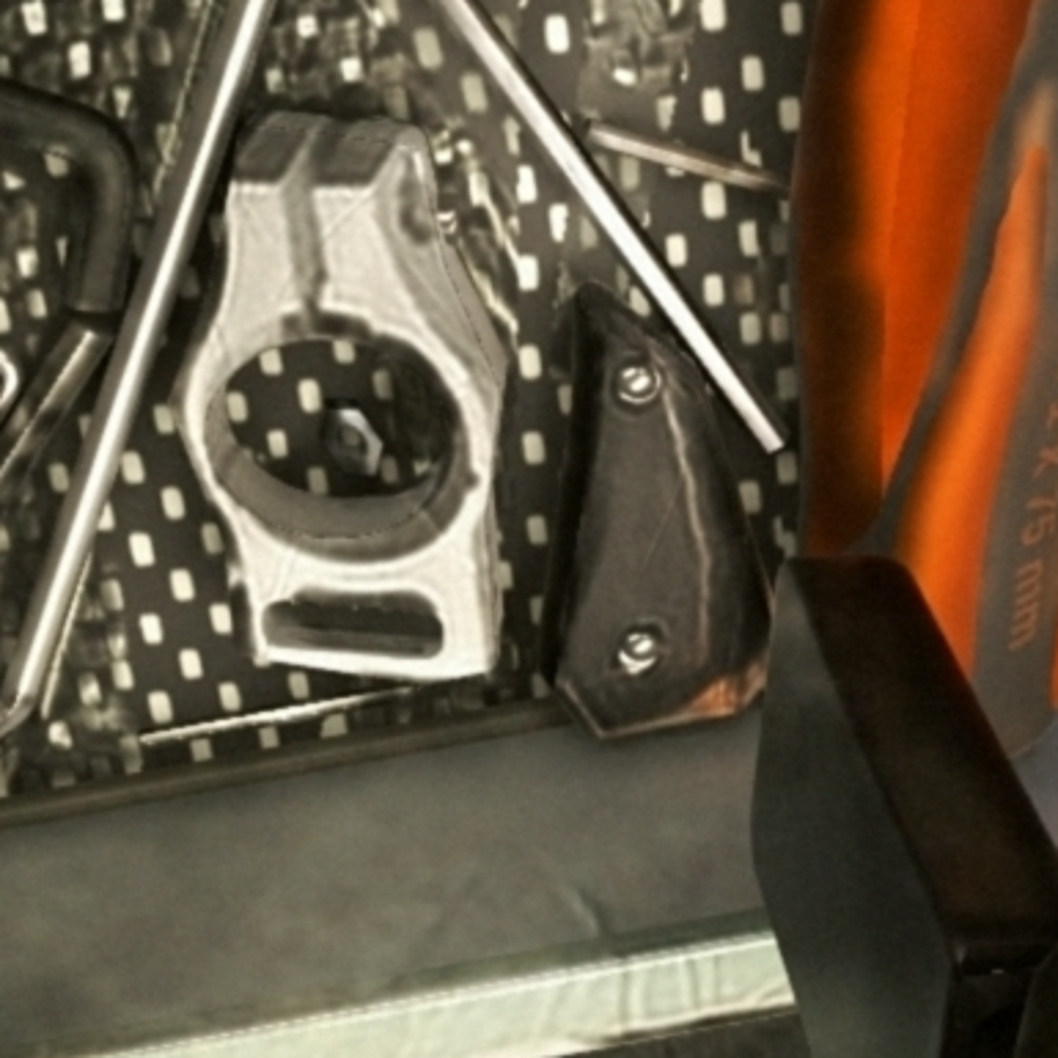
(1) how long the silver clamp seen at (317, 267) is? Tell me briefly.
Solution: It's 0.05 m long.
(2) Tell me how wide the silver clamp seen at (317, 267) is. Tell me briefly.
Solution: Approximately 0.03 m.
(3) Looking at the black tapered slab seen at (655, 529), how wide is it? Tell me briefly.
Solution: I'd estimate 0.02 m.
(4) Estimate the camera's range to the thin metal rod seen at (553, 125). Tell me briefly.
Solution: About 0.21 m from the camera.
